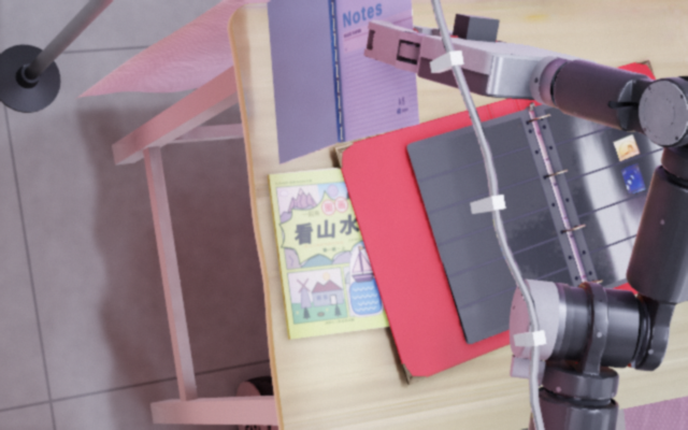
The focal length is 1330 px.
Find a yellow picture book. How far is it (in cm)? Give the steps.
Location: (333, 285)
Edge pixels: (317, 170), (339, 333)
Span in pixels = √((339 − 317)² + (333 − 170)²) = 164 px
True span ≈ 21.0 cm
Distance from the camera = focal length × true span ÷ span in pixels = 1330 × 21.0 ÷ 164 = 170.3 cm
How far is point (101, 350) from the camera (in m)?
2.317
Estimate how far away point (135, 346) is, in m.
2.345
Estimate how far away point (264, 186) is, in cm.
168.4
